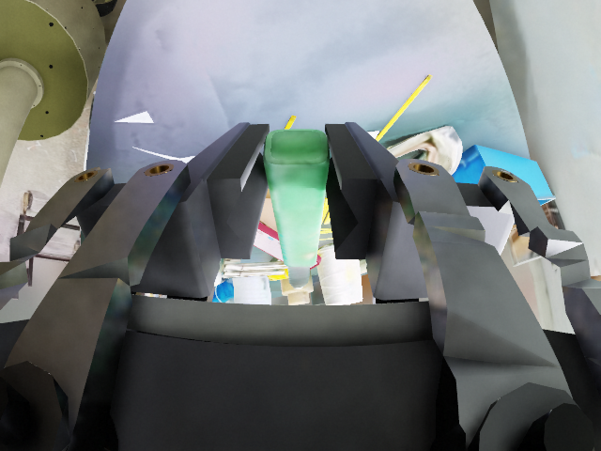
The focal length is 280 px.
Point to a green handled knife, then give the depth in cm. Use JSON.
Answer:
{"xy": [307, 167], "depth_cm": 8.8}

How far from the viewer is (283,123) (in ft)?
0.915

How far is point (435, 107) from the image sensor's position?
272mm

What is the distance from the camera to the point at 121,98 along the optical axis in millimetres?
200

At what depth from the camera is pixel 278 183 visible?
0.315 ft

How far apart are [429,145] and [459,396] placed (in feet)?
1.204

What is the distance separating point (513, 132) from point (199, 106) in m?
0.413

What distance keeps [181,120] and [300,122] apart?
12.0 centimetres

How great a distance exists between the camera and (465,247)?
0.092ft

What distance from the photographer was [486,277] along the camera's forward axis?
24 mm

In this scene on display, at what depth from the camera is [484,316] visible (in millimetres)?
20

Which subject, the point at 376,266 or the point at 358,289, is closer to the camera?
the point at 376,266

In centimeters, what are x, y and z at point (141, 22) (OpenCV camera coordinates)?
(-11.1, -14.2, 14.0)

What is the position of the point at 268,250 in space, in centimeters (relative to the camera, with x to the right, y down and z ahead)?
(-5.0, 3.8, 43.1)

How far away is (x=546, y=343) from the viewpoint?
0.64 inches

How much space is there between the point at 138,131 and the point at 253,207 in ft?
0.794

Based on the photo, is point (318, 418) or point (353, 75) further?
point (353, 75)
